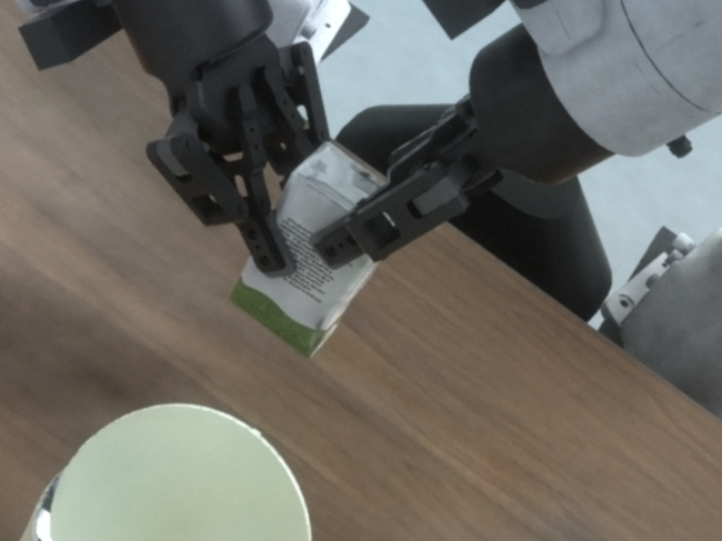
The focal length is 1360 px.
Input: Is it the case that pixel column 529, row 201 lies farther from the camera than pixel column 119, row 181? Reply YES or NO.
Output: YES.
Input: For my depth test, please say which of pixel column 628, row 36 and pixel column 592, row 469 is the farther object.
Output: pixel column 592, row 469
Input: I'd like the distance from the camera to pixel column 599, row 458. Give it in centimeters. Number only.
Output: 91.4
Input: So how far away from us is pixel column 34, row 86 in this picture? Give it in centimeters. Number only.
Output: 93.1
